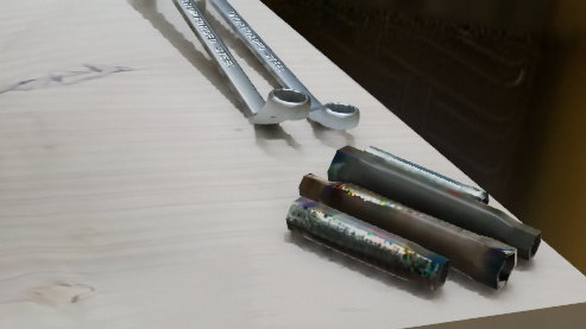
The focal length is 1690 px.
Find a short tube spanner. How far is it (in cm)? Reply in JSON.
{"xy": [367, 235], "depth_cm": 84.1}
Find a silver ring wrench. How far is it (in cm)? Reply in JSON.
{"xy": [278, 106], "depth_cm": 94.0}
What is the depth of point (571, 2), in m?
1.29
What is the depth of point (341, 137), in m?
0.98
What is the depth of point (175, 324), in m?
0.77
